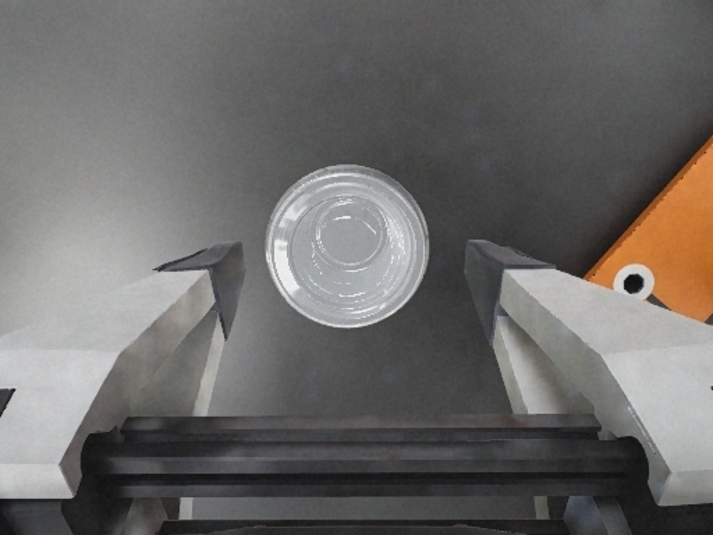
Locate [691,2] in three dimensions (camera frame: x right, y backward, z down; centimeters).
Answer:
(10.2, -18.0, -8.1)

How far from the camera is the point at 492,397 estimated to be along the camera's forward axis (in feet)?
0.68

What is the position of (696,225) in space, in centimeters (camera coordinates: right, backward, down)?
(10.7, -18.5, -1.3)

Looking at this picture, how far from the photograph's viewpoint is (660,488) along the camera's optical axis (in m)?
0.07

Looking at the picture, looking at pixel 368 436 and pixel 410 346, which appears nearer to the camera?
pixel 368 436

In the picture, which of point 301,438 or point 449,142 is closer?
point 301,438

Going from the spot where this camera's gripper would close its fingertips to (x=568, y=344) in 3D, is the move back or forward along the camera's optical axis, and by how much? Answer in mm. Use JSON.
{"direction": "back", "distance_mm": 66}

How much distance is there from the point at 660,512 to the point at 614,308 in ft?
0.12

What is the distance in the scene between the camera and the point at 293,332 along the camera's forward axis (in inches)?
8.03

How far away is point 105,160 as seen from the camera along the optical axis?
19.2 cm

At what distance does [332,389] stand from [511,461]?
0.13 meters

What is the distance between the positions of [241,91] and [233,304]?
0.07 meters

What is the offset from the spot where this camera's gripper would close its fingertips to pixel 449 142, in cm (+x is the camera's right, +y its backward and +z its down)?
(3.0, -2.4, -4.1)

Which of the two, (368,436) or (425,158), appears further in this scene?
(425,158)

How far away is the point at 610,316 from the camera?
102 mm

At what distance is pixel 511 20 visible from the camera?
182 millimetres

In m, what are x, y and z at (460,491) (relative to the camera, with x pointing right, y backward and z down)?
(0.016, -0.089, 0.034)

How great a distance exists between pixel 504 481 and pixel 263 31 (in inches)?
5.94

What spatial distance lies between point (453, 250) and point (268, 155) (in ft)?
0.23

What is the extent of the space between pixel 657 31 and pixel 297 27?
11.2 cm

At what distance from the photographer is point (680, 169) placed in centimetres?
19.0

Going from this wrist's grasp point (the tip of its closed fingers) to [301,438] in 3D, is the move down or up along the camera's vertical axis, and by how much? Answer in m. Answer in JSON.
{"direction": "down", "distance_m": 0.026}

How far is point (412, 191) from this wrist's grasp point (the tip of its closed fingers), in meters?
0.04

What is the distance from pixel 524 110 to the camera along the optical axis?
0.614 feet

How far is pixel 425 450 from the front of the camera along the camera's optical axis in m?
0.09
